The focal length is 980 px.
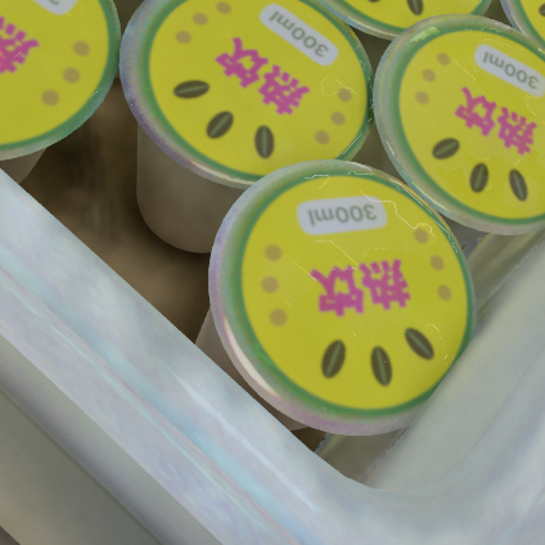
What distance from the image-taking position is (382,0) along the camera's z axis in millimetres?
376

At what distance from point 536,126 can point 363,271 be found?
10.0cm

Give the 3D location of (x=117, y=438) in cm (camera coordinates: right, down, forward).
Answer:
(-3.0, 3.2, 20.5)

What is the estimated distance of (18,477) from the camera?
0.271 metres

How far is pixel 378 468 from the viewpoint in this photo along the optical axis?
1.012ft

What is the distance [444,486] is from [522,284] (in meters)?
0.125

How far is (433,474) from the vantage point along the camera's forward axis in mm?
236

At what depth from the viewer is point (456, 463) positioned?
22.7cm

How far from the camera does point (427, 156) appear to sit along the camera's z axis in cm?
34.9

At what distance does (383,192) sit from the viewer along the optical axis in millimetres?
340

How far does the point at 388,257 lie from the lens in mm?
330

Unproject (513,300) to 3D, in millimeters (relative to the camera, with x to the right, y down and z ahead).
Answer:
(79, 9, 320)

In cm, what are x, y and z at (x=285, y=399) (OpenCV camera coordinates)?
(0.5, 3.7, 30.5)

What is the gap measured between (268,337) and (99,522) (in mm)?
87

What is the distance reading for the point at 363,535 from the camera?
20.9cm
